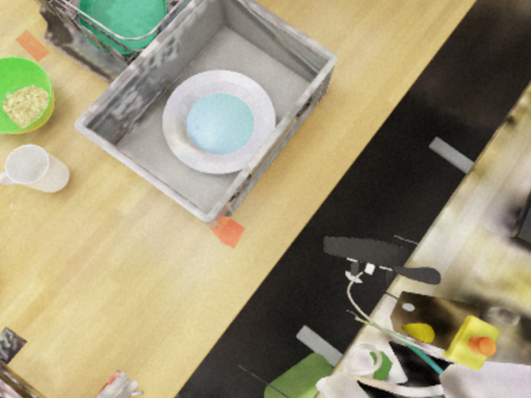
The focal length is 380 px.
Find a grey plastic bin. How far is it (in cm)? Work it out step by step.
Location: (179, 54)
Endpoints: (144, 179), (273, 13)
Size in the image = sqrt((273 - 144)^2 + (179 - 13)^2) = 210 px
True size ≈ 39.6 cm
Depth = focal length * true size / size in the image = 380 * 39.6 / 210 = 71.7 cm
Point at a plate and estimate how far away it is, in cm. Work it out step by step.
Location: (203, 104)
Endpoints: (183, 161), (249, 78)
Size in the image = sqrt((249 - 183)^2 + (161 - 78)^2) = 106 px
True size ≈ 22.6 cm
Depth = focal length * true size / size in the image = 380 * 22.6 / 106 = 81.0 cm
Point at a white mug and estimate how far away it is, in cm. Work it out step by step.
Location: (19, 168)
Endpoints: (31, 187), (39, 146)
Size in the image = sqrt((39 - 31)^2 + (187 - 146)^2) = 42 px
True size ≈ 7.9 cm
Depth = focal length * true size / size in the image = 380 * 7.9 / 42 = 71.5 cm
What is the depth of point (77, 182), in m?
0.746
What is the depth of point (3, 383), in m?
0.615
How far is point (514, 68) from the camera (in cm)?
132.2
